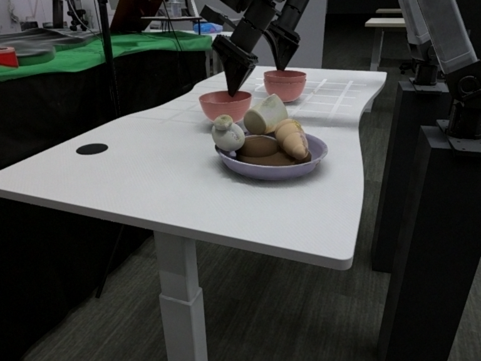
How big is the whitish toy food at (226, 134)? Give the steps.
Real size ~ 6.1 cm
Edge pixels: (214, 120), (238, 148)
Size in pixels = sqrt((238 - 214)**2 + (148 - 120)**2) = 37 px
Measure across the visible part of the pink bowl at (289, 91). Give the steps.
Real size ~ 9.8 cm
Edge pixels: (266, 91), (302, 91)
Size in pixels = 302 - 266 = 36 px
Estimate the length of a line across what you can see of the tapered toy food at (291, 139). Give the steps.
Real size ~ 4.6 cm
Edge pixels: (280, 146), (304, 133)
Size in pixels = sqrt((304 - 280)**2 + (146 - 133)**2) = 27 px
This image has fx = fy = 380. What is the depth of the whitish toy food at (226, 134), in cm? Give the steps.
Depth = focal length * real size / size in pixels = 380 * 6.1 / 37 = 62.6 cm
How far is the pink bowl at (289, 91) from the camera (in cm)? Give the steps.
Depth = focal length * real size / size in pixels = 380 * 9.8 / 36 = 103.4 cm
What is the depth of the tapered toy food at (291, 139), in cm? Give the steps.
Depth = focal length * real size / size in pixels = 380 * 4.6 / 27 = 64.7 cm
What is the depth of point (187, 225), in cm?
49.4
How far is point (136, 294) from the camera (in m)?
1.375
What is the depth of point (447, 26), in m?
0.689
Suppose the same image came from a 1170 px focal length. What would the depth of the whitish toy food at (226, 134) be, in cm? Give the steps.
Depth = focal length * real size / size in pixels = 1170 * 6.1 / 37 = 192.9 cm
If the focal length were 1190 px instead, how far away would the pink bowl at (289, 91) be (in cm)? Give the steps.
Depth = focal length * real size / size in pixels = 1190 * 9.8 / 36 = 323.9 cm
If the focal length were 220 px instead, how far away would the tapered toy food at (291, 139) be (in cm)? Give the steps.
Depth = focal length * real size / size in pixels = 220 * 4.6 / 27 = 37.5 cm
